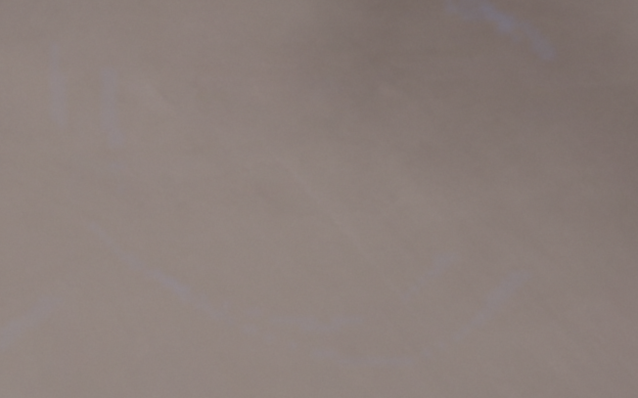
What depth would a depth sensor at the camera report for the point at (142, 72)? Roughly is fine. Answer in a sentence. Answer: In camera coordinates, the point at (142, 72) has a depth of 0.92 m.
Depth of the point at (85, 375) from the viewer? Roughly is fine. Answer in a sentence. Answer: The photo places the point at (85, 375) at a depth of 0.85 m.
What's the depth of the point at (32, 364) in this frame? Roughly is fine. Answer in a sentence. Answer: The point at (32, 364) has a depth from the camera of 0.85 m.
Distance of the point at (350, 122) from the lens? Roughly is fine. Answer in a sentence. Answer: From the lens, the point at (350, 122) is about 0.93 m away.
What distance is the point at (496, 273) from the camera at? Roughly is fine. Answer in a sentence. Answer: Measured from the camera, the point at (496, 273) is 0.91 m away.
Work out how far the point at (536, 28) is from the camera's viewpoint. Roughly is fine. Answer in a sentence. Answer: The depth of the point at (536, 28) is 0.97 m.
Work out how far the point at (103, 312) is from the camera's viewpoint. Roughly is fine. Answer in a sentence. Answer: The range from the camera to the point at (103, 312) is 0.86 m.
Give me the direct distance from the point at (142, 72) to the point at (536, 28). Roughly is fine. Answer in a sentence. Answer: The point at (142, 72) and the point at (536, 28) are 0.12 m apart.
